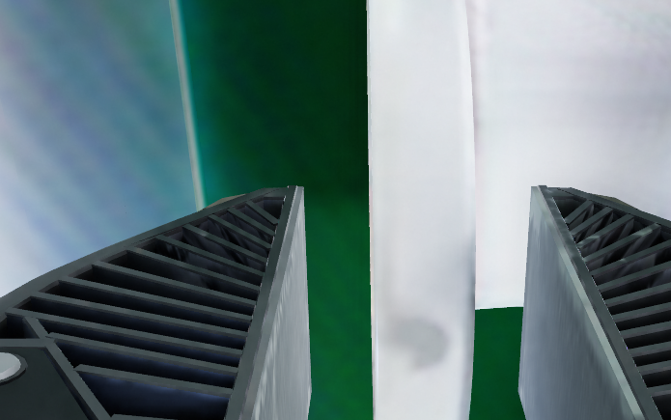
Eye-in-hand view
Input: At what distance from the camera does the spot at (224, 312) appear?
Output: The depth is 3.5 inches.
Input: Need to know the nearer one: the spot at (597, 154) or the spot at (383, 304).
Output: The spot at (383, 304).
Input: how far apart the spot at (456, 79) and the spot at (209, 357)
Output: Around 1.9 inches, point to point.
